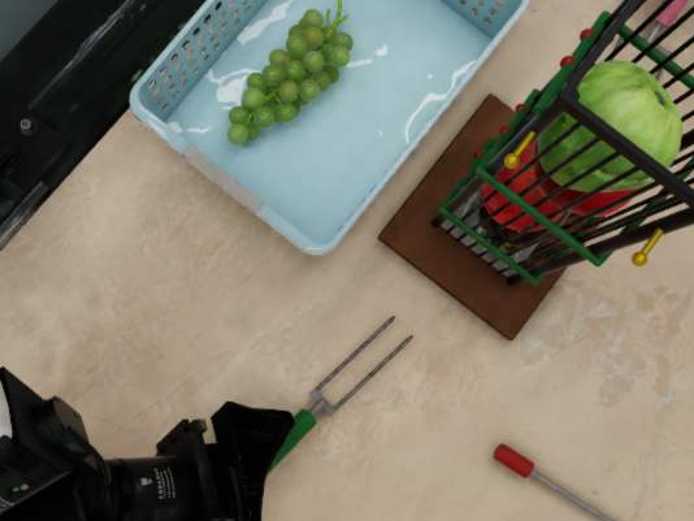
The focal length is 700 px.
Find the distance between the black barred tower at (495,298) and the camera. Tell me briefly. Its depth is about 64.7 centimetres.
what depth is the green fake grapes at (294,85) at
Tell me briefly. About 62.3 centimetres from the camera.
Depth estimate for the light blue plastic basket at (303,195), please. Tell me briefly. Approximately 65.5 centimetres.
The rod at (523,469): less than 100 centimetres from camera? Answer yes or no. yes
How far into the scene is the spot at (556,304), counting from the camera? Tell me briefly. About 66.3 centimetres.
Straight-line distance, the green fake grapes at (294,85) to the light blue plastic basket at (303,195)? Tell me briefly. It's about 9.9 centimetres.
Find the distance between the black barred tower at (495,298) and the spot at (459,251). Tell me briefly. About 5.4 centimetres.
